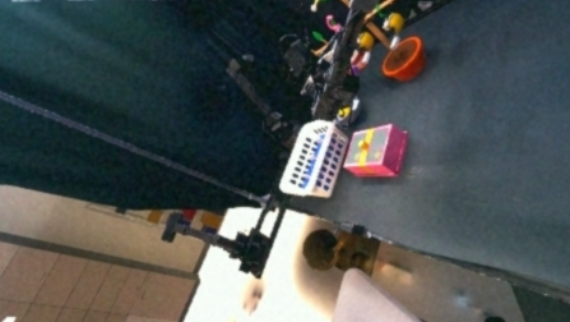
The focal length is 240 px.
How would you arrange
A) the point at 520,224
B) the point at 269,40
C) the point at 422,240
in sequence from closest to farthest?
the point at 520,224 < the point at 422,240 < the point at 269,40

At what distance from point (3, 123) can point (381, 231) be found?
1.176m

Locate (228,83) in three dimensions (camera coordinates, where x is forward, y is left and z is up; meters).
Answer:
(1.133, 0.263, 0.366)

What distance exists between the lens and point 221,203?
1100 mm

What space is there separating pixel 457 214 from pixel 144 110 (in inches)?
41.22

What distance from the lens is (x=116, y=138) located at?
917mm

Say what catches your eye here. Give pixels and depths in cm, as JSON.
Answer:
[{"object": "pink box lid", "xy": [383, 145], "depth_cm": 59.3}, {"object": "white basket", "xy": [329, 132], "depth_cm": 74.8}, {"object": "tree", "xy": [401, 60], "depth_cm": 68.3}]

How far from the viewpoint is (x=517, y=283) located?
33.7 centimetres

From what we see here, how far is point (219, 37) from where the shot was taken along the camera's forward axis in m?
1.071

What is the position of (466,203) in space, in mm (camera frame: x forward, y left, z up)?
(436, -346, -81)

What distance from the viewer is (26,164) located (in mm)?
809

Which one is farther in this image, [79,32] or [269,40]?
[269,40]

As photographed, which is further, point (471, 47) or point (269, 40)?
point (269, 40)

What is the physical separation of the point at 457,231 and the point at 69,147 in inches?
45.77

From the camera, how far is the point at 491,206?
1.313ft

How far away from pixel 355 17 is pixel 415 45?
0.479 meters

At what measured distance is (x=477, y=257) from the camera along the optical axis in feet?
1.272

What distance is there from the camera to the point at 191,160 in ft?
3.312
